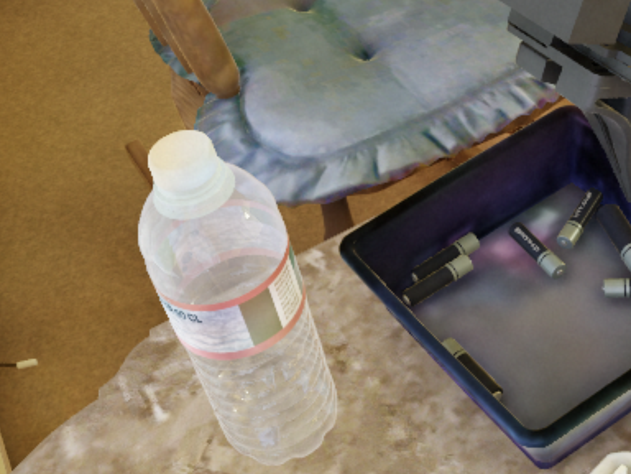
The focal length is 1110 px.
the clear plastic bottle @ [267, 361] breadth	6 cm.
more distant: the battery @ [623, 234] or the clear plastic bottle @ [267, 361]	The battery.
